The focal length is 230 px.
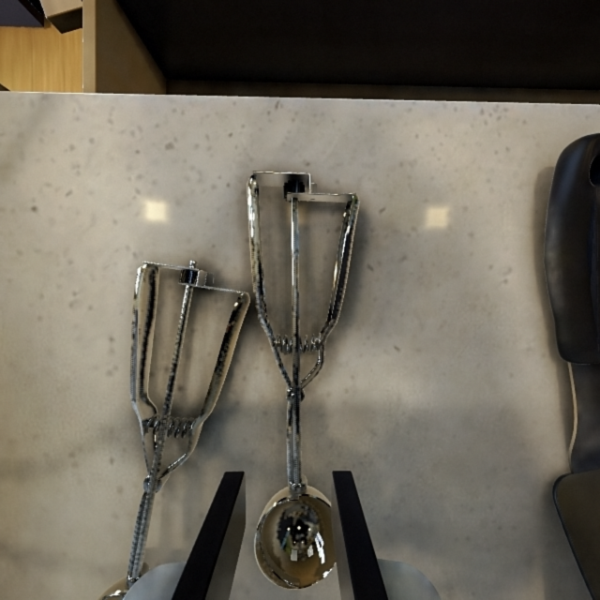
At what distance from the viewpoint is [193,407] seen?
14.3 cm

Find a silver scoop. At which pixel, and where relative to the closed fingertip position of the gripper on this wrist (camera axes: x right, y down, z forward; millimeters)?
(294, 536), offset (1, 58, 42)

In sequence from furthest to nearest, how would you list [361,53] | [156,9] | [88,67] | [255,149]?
[361,53], [156,9], [88,67], [255,149]

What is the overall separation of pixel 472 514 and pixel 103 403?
0.241 m

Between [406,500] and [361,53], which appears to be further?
[361,53]

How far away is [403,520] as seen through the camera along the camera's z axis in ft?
0.478

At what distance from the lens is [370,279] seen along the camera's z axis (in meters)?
0.140

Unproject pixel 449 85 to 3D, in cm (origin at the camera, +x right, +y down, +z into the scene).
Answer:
(20.3, -29.1, 31.4)

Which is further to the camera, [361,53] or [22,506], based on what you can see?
[361,53]

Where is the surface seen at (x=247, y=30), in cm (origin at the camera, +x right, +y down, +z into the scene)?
(-5.7, -29.5, 25.3)

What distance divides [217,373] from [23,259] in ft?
0.458

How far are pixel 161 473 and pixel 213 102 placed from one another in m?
0.212

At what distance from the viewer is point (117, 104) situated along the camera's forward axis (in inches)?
5.38

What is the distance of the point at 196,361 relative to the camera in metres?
0.142

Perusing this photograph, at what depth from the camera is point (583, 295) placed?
125mm

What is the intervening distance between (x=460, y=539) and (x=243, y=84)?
1.666 feet

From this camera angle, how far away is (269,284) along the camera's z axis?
0.461 feet

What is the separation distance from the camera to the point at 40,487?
0.145 meters
